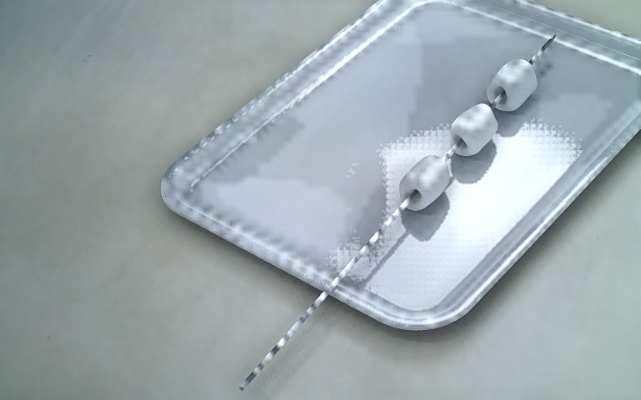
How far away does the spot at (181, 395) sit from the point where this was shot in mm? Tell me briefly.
Close to 578 millimetres.
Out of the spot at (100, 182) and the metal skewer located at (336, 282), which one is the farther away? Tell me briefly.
The spot at (100, 182) is further away.
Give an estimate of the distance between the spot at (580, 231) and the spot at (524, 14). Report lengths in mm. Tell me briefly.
Roughly 181 millimetres.
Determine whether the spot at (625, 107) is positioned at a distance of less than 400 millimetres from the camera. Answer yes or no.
no
